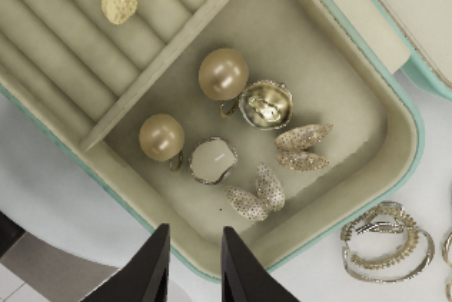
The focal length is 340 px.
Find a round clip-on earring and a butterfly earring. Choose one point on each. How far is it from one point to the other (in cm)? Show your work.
Round clip-on earring: at (269, 96), depth ≈ 13.6 cm
Butterfly earring: at (269, 196), depth ≈ 15.0 cm
Offset in the image plane ≈ 4.1 cm
Depth offset = 15.0 - 13.6 = 1.4 cm
Total distance = sqrt(offset in the image plane^2 + depth offset^2) = sqrt(4.1^2 + 1.4^2) = 4.3 cm
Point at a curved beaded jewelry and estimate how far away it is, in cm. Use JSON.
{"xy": [408, 242], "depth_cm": 15.9}
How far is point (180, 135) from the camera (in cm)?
14.0
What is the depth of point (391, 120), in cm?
13.3
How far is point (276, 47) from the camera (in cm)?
13.3
